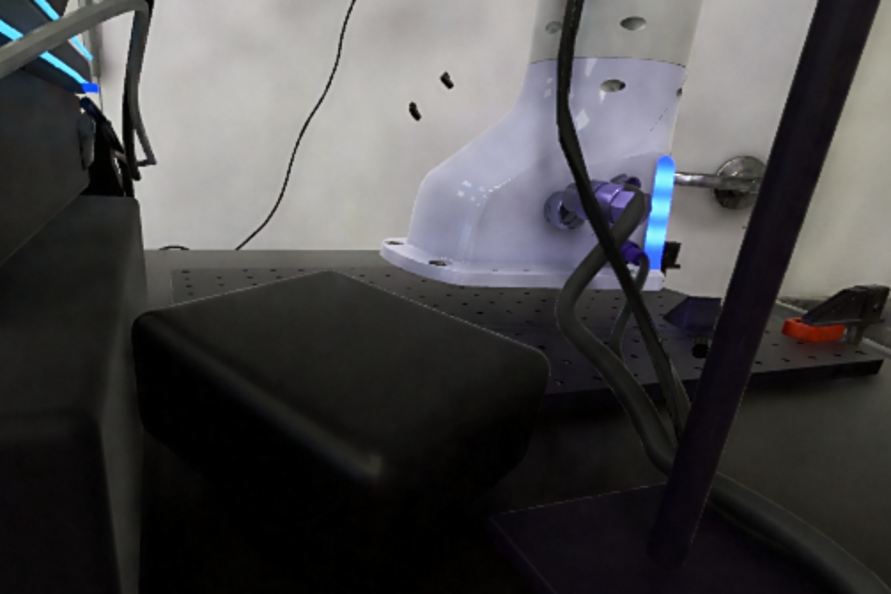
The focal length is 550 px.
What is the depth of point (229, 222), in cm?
106.8
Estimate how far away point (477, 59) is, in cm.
92.6
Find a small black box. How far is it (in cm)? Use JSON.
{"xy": [365, 454], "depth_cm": 13.2}
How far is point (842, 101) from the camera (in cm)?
12.2
